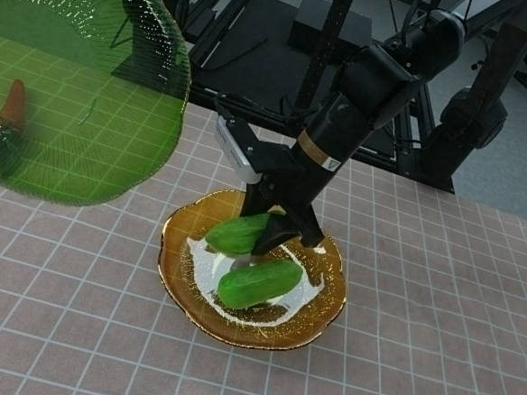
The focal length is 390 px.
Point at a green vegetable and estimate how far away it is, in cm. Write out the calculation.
Location: (283, 280)
Endpoints: (255, 265), (266, 301)
Size in pixels = √((266 − 255)² + (301 − 265)²) = 38 px
Physical size ≈ 4.8 cm
Distance = focal length × physical size / size in pixels = 390 × 4.8 / 38 = 49.3 cm
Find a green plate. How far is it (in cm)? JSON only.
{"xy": [71, 96], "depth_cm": 33.7}
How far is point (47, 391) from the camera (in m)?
0.378
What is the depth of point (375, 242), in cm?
64.7
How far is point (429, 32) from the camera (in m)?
0.370
